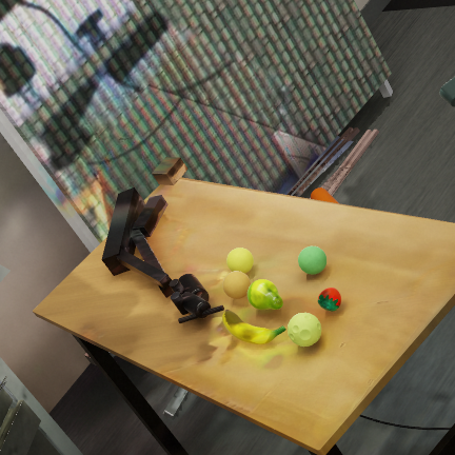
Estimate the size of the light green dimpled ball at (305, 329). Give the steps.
Actual size: about 6.4 cm
Edge pixels: (287, 329), (321, 329)
Size in pixels = 321 - 287 = 34 px
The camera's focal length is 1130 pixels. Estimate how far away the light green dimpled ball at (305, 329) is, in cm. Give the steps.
Depth = focal length * actual size / size in pixels = 1130 * 6.4 / 34 = 212.7 cm
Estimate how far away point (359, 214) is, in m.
2.455
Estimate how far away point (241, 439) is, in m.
3.224
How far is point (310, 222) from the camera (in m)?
2.531
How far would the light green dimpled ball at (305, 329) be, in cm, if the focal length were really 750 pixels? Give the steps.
Depth = focal length * actual size / size in pixels = 750 * 6.4 / 34 = 141.2 cm
